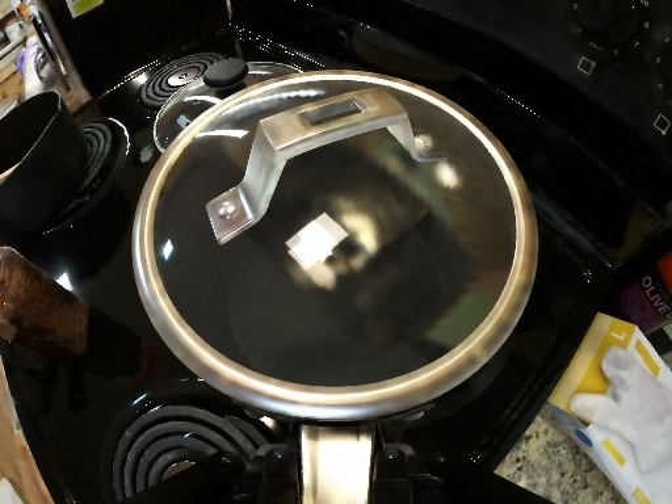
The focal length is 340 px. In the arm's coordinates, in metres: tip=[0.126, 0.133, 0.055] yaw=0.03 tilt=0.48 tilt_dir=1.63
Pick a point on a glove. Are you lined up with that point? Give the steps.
Glove: at (643, 404)
Where the gripper would land: (337, 429)
Error right in the image ≈ 0.286 m
Error up in the image ≈ -0.023 m, after correcting for the viewing angle (in raw pixels, the point is above the landing spot)
Image right, in the arm's axes = (cos(yaw), sin(yaw)) = (cos(0.03), sin(0.03)) = (1.000, 0.030)
Image up, in the arm's axes = (-sin(yaw), cos(yaw)) = (-0.030, 1.000)
Move = error right × image right + error up × image up = 0.286 × (1.000, 0.030) + (-0.023) × (-0.030, 1.000) = (0.287, -0.014) m
New position = tip + move = (0.126, 0.133) + (0.287, -0.014) = (0.413, 0.119) m
Distance to move = √(0.287² + (-0.014)²) = 0.287 m
Lined up (within 0.02 m)? 0.287 ≥ 0.02, so no
